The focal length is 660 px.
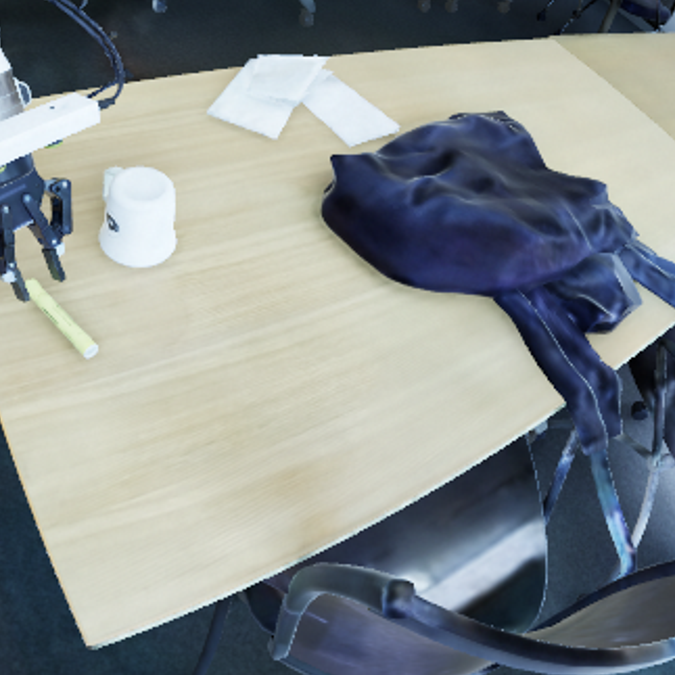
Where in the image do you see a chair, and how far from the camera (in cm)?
(471,594), 89.6 cm

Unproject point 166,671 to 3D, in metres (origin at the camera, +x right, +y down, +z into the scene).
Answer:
(-0.295, 0.650, 1.134)

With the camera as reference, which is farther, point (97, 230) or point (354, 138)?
point (354, 138)

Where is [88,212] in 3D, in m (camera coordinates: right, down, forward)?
(-0.312, -0.154, 0.780)

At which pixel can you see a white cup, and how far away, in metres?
(138, 197), 0.697 metres

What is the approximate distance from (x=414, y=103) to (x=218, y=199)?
48.3 cm

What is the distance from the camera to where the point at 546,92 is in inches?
52.57

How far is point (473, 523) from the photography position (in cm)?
96.6

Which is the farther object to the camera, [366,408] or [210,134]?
[210,134]

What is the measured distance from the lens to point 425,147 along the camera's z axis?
0.974 m

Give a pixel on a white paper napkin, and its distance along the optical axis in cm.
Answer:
(337,103), 106.7 cm

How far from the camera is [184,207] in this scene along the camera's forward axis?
2.727 feet

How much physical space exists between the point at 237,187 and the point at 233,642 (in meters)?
0.877

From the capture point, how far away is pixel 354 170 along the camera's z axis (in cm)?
87.5

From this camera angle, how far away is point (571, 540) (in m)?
1.556

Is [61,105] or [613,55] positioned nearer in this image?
[61,105]

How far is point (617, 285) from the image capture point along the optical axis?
0.894m

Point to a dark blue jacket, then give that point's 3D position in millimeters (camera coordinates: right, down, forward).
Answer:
(414,199), at (104, -179, 859)

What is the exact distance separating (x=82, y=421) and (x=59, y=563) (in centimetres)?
14.9

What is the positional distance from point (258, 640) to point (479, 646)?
94.5cm

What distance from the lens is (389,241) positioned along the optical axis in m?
0.838
